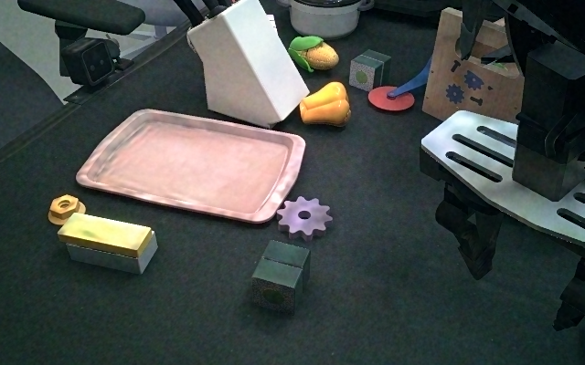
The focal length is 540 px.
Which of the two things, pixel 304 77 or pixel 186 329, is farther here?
pixel 304 77

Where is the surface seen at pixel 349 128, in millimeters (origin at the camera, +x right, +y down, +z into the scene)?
(69, -66, 662)

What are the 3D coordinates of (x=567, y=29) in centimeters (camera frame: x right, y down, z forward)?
(10.1, -5.7, 20.1)

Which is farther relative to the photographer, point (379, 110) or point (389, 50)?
point (389, 50)

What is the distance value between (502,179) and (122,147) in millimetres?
445

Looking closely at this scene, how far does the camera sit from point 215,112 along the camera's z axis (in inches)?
26.78

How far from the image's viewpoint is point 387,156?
0.619 meters

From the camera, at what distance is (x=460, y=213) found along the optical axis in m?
0.345

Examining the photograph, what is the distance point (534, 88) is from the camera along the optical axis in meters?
0.259

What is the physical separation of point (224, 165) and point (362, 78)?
0.785 ft

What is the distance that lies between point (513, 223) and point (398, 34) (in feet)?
1.414

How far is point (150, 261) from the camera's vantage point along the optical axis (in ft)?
1.621

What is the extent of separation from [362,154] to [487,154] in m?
0.291

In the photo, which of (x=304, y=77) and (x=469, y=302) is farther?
(x=304, y=77)

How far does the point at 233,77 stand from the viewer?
628 millimetres

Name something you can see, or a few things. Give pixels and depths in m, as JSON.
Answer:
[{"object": "lidded pot", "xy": [338, 17], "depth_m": 0.811}, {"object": "toy knife", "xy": [195, 15], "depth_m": 0.612}, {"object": "green sushi slice", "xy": [276, 280], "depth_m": 0.432}, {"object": "pink rectangular slab", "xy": [218, 152], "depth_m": 0.617}, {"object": "blue curved toy", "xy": [412, 87], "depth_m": 0.713}]

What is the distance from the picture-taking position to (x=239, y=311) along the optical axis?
0.453 metres

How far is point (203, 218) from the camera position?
0.538 meters
